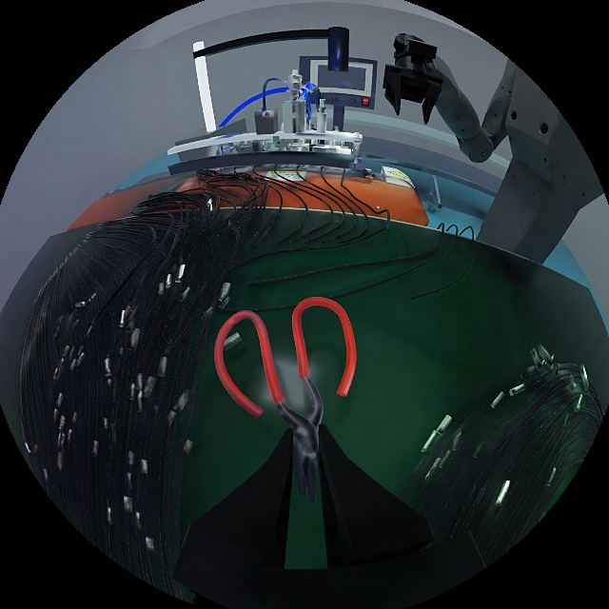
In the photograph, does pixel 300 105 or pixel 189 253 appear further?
pixel 300 105

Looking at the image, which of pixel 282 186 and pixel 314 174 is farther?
pixel 314 174

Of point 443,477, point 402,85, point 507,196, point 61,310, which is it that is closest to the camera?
point 443,477

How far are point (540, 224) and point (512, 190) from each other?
0.411ft

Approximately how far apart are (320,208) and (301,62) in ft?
2.16

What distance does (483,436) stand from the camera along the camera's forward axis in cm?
11.4

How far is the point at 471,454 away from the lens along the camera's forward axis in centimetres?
10.5

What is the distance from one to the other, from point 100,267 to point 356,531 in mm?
404

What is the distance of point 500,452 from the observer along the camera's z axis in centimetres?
9.9

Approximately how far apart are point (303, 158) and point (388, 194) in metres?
0.18

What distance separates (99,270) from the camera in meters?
0.23

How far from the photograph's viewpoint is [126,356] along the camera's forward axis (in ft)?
0.53

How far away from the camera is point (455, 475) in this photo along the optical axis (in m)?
0.10

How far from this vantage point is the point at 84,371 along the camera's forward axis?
14.8cm

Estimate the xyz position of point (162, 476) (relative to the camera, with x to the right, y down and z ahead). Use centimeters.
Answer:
(-11.0, 13.3, 10.8)

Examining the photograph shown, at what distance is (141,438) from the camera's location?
0.12 meters

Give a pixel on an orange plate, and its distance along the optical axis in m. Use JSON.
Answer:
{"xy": [396, 201], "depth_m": 0.328}

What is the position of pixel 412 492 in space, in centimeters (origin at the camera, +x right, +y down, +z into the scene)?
(7.9, 13.8, 10.6)

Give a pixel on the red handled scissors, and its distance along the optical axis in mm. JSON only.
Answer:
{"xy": [309, 449], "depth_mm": 93}

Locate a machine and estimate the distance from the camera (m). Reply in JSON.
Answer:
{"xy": [230, 147], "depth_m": 0.420}
